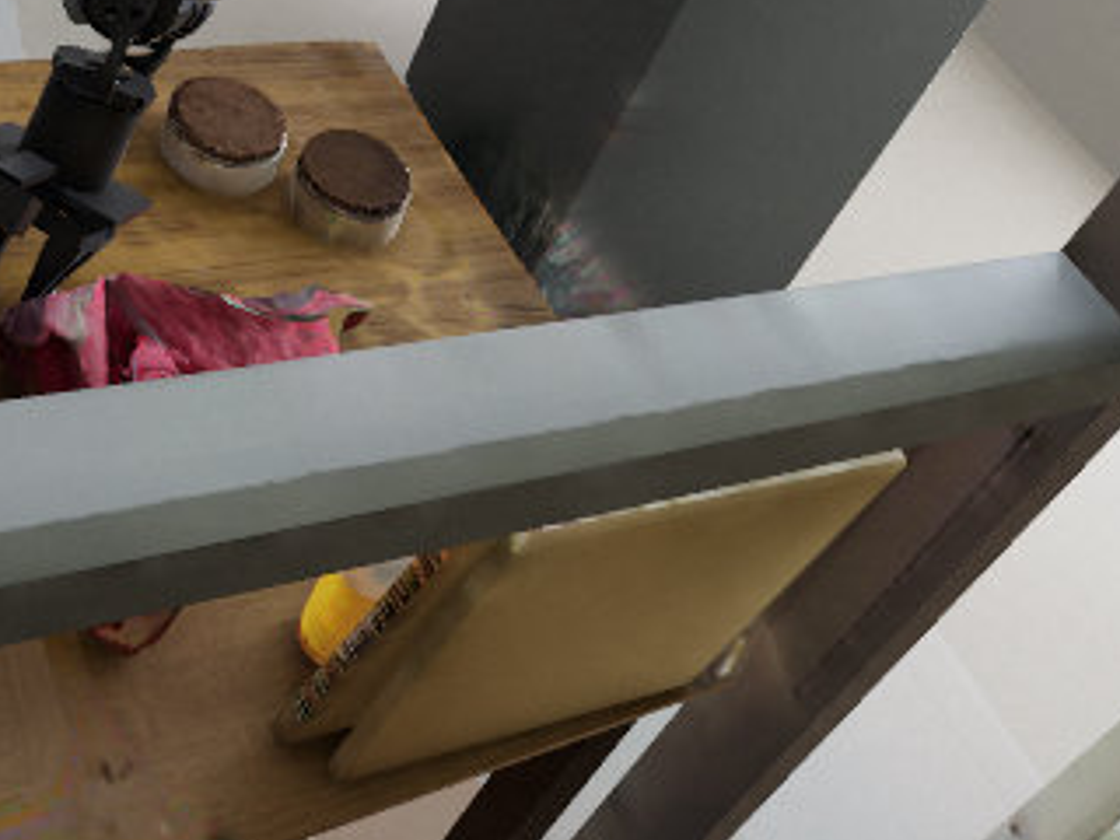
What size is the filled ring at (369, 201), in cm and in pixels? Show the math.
True size ≈ 8.4 cm
Edge pixels: (294, 165), (404, 213)
Size in pixels = √((404 − 294)² + (213 − 165)²) = 120 px
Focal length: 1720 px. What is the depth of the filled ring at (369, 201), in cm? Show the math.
Depth = focal length × true size ÷ size in pixels = 1720 × 8.4 ÷ 120 = 120.4 cm
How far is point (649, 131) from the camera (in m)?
2.194
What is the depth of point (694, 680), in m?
1.013
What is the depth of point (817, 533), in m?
0.878
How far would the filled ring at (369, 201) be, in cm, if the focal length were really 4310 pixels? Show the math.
Depth = focal length × true size ÷ size in pixels = 4310 × 8.4 ÷ 120 = 301.7 cm
